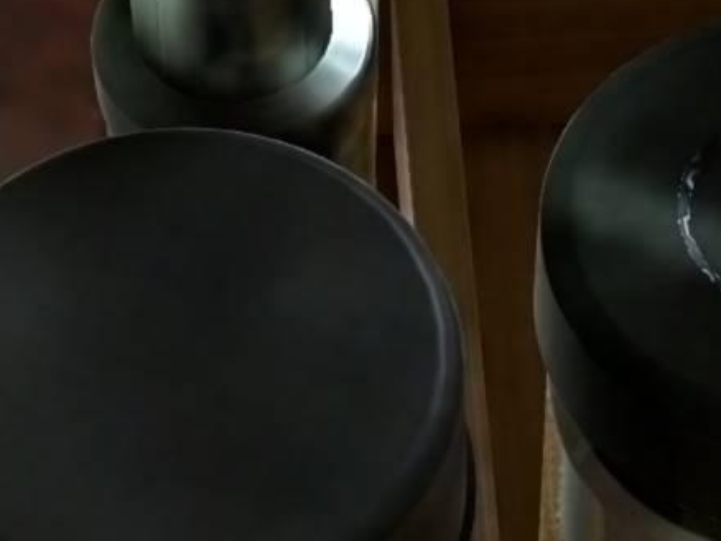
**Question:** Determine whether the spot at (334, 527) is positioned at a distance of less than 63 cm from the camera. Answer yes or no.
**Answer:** yes

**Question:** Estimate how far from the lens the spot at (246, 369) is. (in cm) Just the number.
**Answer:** 27.1

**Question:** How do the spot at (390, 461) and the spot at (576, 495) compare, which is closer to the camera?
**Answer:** spot at (390, 461)

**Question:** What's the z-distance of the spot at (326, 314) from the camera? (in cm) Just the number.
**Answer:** 27.4

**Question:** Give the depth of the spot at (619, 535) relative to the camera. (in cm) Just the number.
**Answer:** 32.8

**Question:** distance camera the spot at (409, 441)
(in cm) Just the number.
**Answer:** 26.8

